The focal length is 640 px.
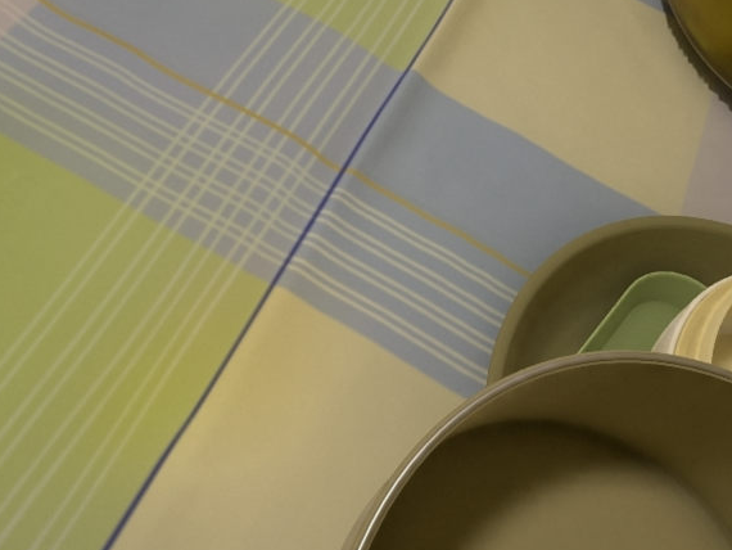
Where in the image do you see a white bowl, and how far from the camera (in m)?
[672,334], 0.228 m

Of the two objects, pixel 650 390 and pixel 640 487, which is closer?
pixel 650 390

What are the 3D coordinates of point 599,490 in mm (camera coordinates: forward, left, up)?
(151, -55, -50)

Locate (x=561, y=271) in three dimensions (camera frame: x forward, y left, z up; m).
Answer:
(0.279, -0.085, 0.001)

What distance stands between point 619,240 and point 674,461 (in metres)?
0.160

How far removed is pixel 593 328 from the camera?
0.304m

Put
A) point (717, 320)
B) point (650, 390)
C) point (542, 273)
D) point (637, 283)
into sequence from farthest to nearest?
point (637, 283), point (542, 273), point (717, 320), point (650, 390)

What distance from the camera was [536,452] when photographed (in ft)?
0.498

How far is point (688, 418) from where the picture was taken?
0.132 meters

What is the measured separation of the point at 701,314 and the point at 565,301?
0.230 ft

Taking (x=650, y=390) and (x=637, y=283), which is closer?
(x=650, y=390)

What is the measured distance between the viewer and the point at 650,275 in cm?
29.8

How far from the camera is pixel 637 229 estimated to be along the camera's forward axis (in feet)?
0.955

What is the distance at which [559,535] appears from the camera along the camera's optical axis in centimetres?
14.5

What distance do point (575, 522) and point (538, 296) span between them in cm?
13.6

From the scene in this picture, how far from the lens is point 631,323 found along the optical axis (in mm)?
302

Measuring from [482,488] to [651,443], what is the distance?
1.60 inches

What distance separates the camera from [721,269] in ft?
1.014
